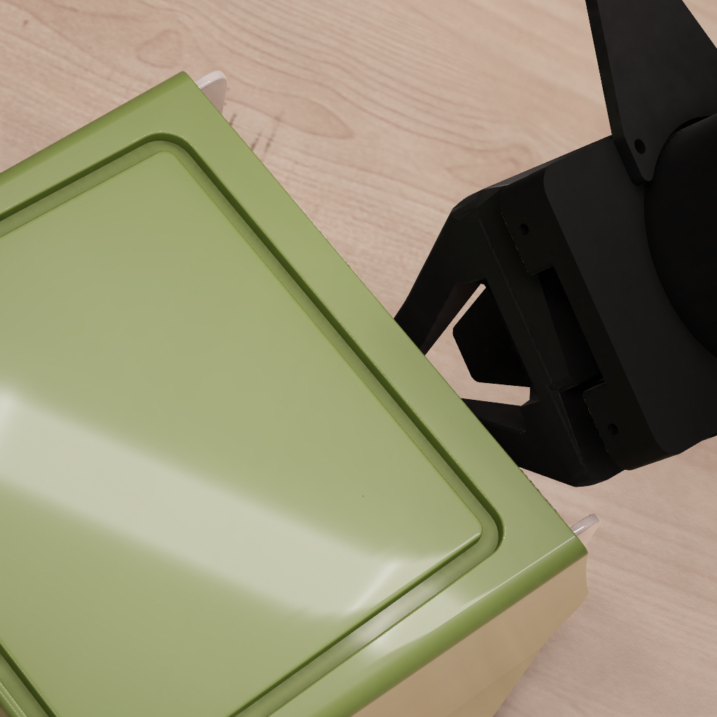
the spot at pixel (587, 645) observed depth: 706 millimeters
the spot at pixel (654, 605) depth from viewpoint: 717 millimeters
further back: the spot at pixel (687, 506) or the spot at pixel (517, 424): The spot at pixel (687, 506)
3D dist the spot at pixel (654, 605) to the spot at pixel (656, 365): 169 millimeters
the spot at pixel (656, 365) camera range: 561 millimeters
camera range to the spot at pixel (169, 293): 577 millimeters
sensor-to-spot at pixel (559, 353) distance: 577 millimeters
